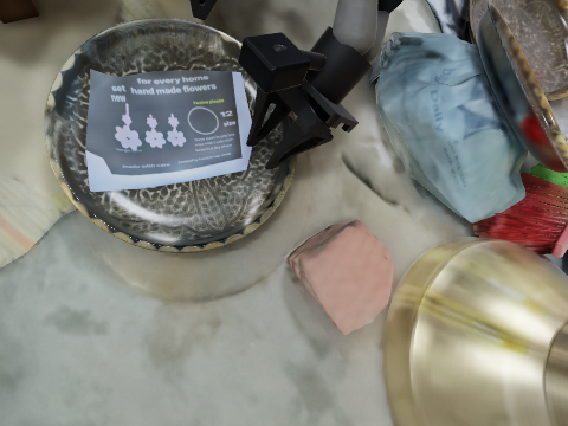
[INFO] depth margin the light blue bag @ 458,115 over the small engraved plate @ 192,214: 8 cm.
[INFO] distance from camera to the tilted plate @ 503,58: 38 cm.
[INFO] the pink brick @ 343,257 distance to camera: 38 cm.
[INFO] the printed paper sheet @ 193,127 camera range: 37 cm.
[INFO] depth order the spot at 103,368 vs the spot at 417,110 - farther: The spot at 417,110.
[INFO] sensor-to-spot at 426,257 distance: 47 cm.
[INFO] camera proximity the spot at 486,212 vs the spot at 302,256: The spot at 302,256.
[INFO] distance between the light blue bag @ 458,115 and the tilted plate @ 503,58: 7 cm.
